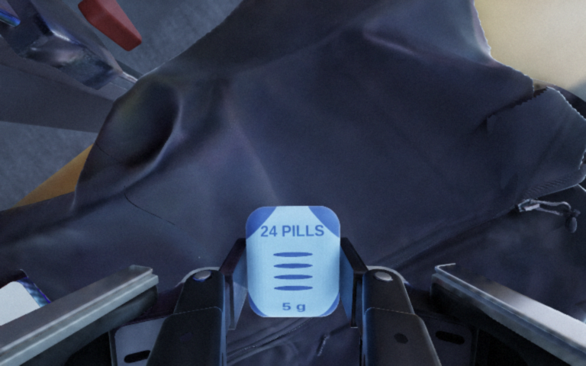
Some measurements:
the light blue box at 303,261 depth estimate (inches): 4
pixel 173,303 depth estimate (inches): 3
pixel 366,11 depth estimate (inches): 6
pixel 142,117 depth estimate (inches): 6
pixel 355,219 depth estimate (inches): 7
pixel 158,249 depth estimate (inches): 7
